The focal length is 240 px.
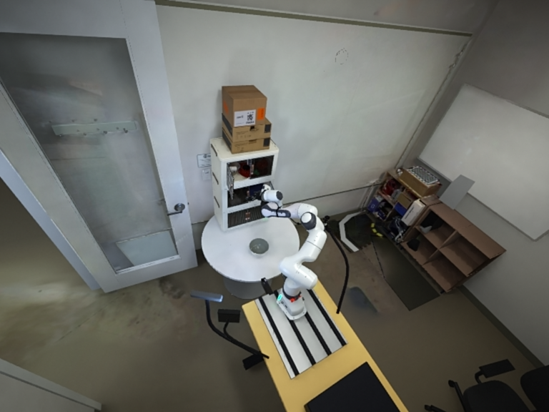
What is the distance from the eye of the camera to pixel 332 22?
1730mm

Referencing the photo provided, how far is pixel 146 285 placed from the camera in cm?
258.7

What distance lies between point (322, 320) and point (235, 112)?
59.43 inches

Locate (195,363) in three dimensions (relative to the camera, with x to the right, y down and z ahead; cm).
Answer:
(-69.4, 137.8, 214.5)

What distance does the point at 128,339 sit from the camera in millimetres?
2209

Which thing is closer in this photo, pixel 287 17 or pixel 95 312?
pixel 287 17

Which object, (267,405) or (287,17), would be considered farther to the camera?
(267,405)

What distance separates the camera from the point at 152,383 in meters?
2.005

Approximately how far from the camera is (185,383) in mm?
2035

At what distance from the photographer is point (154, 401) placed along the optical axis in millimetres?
1927

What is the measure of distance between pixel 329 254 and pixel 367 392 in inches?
74.75

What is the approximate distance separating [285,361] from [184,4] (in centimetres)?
212.4

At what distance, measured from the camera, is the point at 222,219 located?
2191mm

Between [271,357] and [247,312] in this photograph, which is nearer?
[271,357]

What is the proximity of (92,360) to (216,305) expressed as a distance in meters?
1.081

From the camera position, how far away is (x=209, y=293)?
134.4 cm

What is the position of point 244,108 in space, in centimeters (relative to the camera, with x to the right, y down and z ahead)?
(-19.9, -63.9, 160.0)
